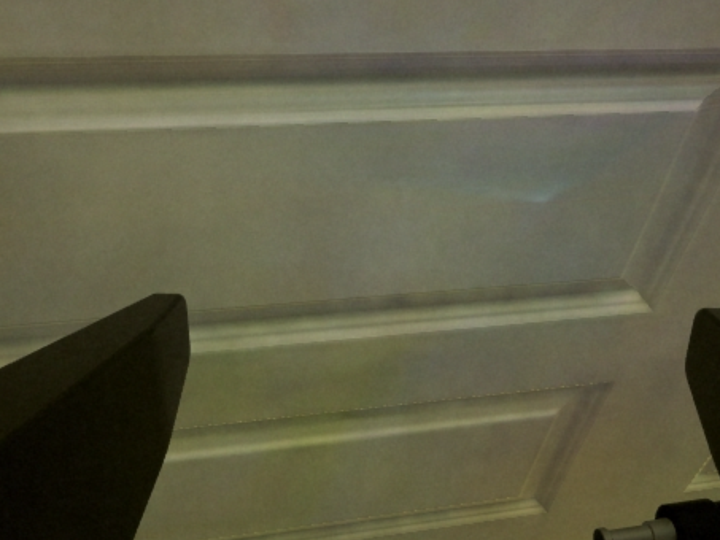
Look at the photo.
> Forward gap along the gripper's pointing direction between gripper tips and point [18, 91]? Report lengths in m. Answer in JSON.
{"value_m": 0.321}
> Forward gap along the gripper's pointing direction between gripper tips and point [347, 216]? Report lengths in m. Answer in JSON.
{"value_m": 0.390}
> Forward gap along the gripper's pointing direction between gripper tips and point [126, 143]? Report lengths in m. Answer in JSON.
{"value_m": 0.336}
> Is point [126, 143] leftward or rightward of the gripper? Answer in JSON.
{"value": "left"}
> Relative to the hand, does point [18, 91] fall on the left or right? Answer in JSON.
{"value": "left"}
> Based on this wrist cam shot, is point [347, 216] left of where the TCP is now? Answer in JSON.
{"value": true}
